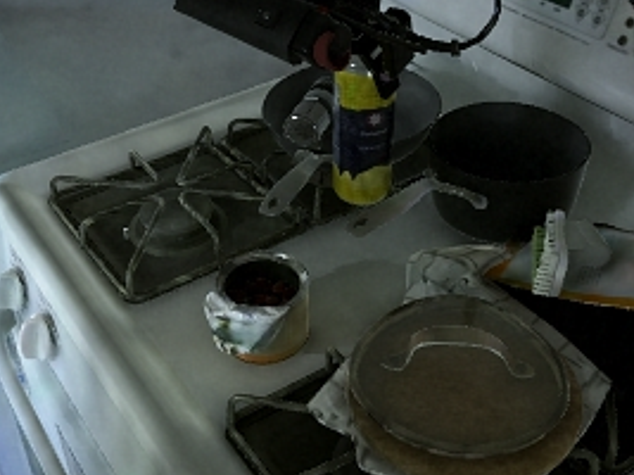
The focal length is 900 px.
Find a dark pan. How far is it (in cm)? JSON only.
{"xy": [523, 165], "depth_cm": 101.6}
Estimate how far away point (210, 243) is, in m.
0.978
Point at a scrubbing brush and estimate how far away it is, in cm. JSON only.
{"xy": [547, 274], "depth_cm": 76.8}
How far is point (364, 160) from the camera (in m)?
0.826
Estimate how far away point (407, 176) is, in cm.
106.0
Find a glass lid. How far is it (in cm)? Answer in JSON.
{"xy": [419, 359], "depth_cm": 69.4}
